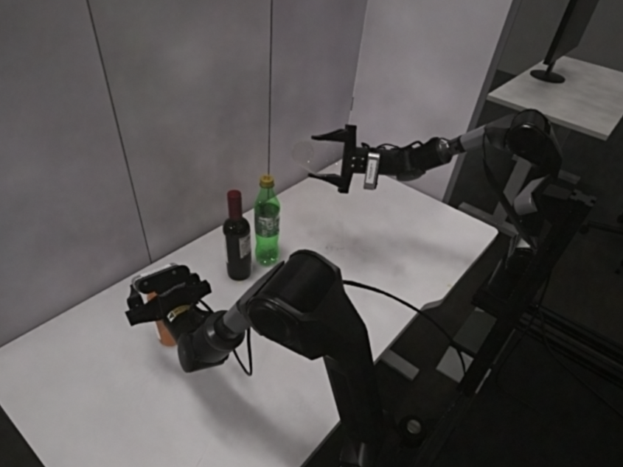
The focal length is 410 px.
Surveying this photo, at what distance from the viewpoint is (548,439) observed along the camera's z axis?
0.753m

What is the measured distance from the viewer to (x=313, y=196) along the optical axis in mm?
1325

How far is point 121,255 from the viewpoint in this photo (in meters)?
0.958

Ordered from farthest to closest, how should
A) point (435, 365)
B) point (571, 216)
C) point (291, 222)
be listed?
point (435, 365) → point (291, 222) → point (571, 216)

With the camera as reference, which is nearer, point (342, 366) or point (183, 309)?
point (342, 366)

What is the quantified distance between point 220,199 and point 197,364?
1.995ft

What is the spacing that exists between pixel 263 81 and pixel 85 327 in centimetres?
69.6

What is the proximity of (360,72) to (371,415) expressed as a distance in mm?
1140

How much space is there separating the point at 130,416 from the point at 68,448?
0.100m

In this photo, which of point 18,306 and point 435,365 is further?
point 435,365

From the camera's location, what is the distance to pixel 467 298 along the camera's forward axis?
2.051 m

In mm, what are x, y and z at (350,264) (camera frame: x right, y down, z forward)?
(105, 85, 1090)

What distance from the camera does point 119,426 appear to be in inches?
28.39

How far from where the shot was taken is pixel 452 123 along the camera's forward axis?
4.051 feet

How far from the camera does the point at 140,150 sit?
881mm

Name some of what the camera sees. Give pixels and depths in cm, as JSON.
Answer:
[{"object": "dark wine bottle", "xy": [239, 236], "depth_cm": 92.5}, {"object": "green soda bottle", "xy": [263, 251], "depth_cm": 103.2}, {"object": "transparent cup", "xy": [322, 159], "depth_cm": 92.9}]

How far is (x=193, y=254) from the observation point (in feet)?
3.536

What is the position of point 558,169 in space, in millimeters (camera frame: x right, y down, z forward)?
(481, -121, 795)
